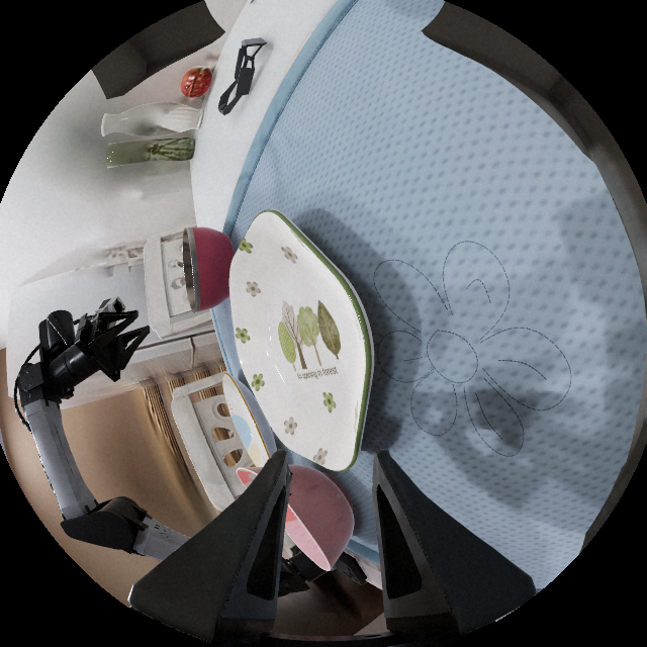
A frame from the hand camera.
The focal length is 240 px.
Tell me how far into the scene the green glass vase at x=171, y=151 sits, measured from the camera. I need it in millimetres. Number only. 492
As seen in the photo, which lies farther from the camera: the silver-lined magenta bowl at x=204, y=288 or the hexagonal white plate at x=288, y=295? silver-lined magenta bowl
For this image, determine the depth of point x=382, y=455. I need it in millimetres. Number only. 79
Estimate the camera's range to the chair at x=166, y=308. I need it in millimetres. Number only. 544
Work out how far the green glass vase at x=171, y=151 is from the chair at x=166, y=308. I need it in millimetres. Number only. 501
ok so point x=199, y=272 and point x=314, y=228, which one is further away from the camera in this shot point x=199, y=272
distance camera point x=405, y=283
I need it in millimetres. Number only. 109
